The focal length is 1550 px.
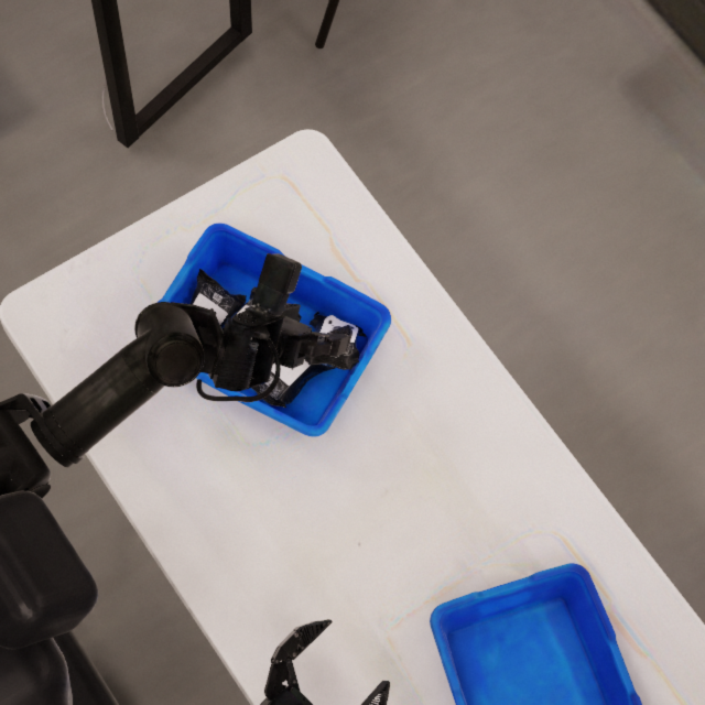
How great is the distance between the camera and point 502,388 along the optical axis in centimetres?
236.7

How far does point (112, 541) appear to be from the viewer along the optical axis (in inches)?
118.83

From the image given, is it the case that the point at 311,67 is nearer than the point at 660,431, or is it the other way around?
the point at 660,431

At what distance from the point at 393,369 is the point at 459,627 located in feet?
1.348

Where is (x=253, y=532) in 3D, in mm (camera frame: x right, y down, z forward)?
(-144, 263, 2260)

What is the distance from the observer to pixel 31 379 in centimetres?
314.4

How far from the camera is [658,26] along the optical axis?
3.551m

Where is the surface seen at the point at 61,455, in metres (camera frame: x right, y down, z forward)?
(-0.375, 0.133, 1.995)

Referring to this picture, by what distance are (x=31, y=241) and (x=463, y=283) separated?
916 mm

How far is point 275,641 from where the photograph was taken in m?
2.198

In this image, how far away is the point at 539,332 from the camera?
323.4cm

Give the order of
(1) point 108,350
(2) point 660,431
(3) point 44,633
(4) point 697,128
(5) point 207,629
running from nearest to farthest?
(3) point 44,633 < (5) point 207,629 < (1) point 108,350 < (2) point 660,431 < (4) point 697,128

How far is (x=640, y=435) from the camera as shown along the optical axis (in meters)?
3.153

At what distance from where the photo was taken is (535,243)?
331.6cm

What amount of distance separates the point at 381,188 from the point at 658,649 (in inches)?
56.21

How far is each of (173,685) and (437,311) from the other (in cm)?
97.4

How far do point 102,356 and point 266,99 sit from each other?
1.224 meters

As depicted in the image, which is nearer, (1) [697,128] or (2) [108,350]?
(2) [108,350]

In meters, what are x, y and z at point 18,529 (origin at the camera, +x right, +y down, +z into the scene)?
(-0.332, 0.175, 1.535)

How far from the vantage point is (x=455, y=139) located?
341.0 cm

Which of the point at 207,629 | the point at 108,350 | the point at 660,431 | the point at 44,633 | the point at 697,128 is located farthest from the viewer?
the point at 697,128

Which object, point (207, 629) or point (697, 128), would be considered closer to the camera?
point (207, 629)

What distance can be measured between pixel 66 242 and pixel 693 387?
52.94 inches
